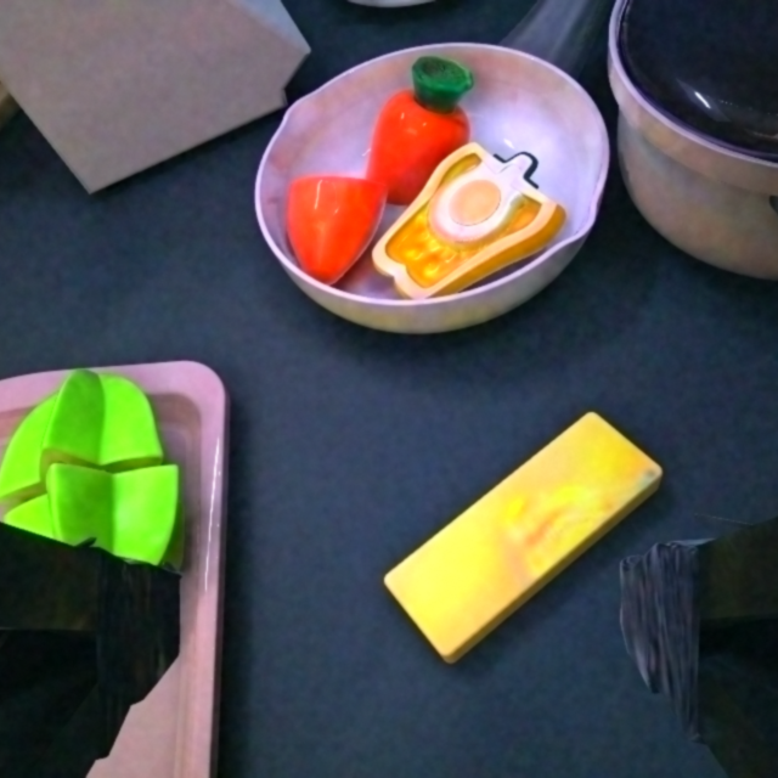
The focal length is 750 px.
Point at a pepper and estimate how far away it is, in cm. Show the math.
Pixel: (491, 226)
Endpoints: (374, 266), (533, 181)
Apparent size = sqrt((533 - 374)^2 + (266 - 181)^2) = 180 px
True size ≈ 5.7 cm
Distance = focal length * true size / apparent size = 750 * 5.7 / 180 = 23.8 cm
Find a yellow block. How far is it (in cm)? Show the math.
Pixel: (472, 579)
Endpoints: (414, 623), (631, 442)
Apparent size = sqrt((631 - 414)^2 + (623 - 442)^2) = 283 px
True size ≈ 7.6 cm
Distance = focal length * true size / apparent size = 750 * 7.6 / 283 = 20.1 cm
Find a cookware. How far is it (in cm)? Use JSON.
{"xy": [740, 227], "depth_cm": 21.2}
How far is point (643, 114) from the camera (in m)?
0.205
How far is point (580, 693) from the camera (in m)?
0.189
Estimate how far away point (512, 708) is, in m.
0.190
